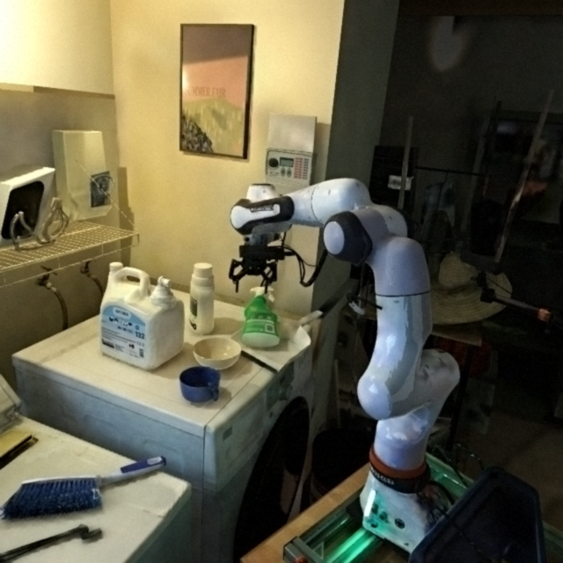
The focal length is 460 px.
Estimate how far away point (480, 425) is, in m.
2.33
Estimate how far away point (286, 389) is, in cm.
137.5
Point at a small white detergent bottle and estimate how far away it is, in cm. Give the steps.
Pixel: (199, 318)
Endpoints: (201, 334), (202, 278)
Apparent size = sqrt((202 - 201)^2 + (334 - 278)^2) = 56 px
Physical size ≈ 19.2 cm
Distance = focal length * physical size / apparent size = 460 * 19.2 / 56 = 157.7 cm
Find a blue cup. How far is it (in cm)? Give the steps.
Pixel: (201, 396)
Endpoints: (179, 384), (219, 384)
Apparent size = 219 - 179 = 40 px
Physical size ≈ 10.2 cm
Distance = focal length * physical size / apparent size = 460 * 10.2 / 40 = 117.3 cm
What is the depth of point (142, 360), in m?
1.30
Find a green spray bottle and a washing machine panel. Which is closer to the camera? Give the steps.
Green spray bottle: pixel (262, 318), depth ≈ 150.4 cm
Washing machine panel: pixel (224, 451), depth ≈ 114.2 cm
Depths: 114.2 < 150.4
Closer: washing machine panel
